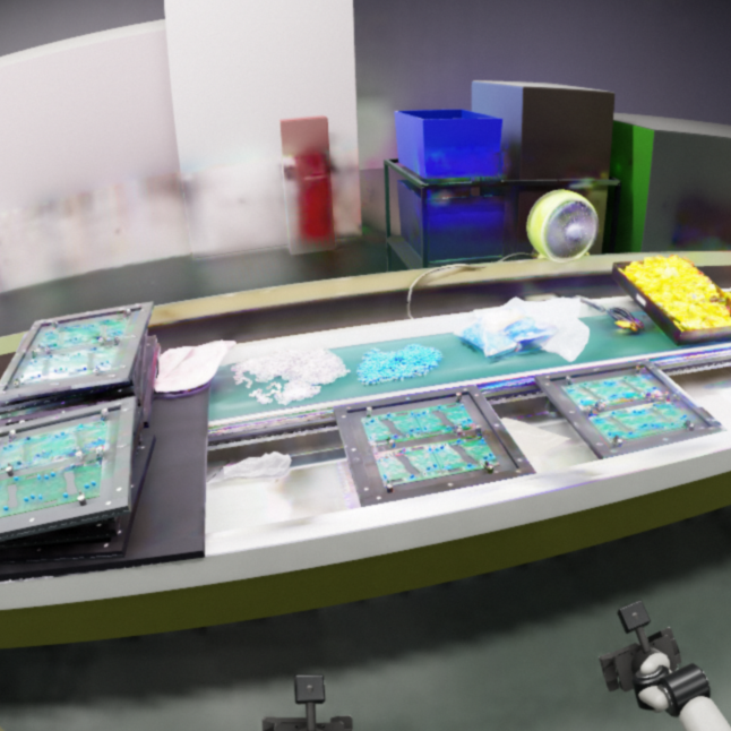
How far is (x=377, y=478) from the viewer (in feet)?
2.838

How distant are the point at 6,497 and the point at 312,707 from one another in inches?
20.08

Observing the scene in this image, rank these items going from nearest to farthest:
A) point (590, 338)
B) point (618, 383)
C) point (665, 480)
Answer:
point (665, 480), point (618, 383), point (590, 338)

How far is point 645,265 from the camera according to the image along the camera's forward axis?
130.8 centimetres

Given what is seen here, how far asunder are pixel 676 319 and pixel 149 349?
1100 mm

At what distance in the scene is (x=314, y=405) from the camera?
103.4 cm

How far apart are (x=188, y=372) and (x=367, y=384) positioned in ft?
1.080

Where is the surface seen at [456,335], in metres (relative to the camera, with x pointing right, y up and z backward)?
(0.187, 0.063, -1.229)

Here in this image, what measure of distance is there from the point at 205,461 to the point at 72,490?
23.1 centimetres

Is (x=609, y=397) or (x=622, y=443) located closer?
(x=622, y=443)

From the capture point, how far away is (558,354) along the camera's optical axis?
3.762ft

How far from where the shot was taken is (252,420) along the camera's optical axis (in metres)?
1.022

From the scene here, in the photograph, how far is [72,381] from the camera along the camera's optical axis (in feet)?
2.958

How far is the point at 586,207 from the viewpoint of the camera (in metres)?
1.423

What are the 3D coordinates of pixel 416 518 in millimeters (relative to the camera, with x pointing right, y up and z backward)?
(67, -202, -774)

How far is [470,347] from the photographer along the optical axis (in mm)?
1189
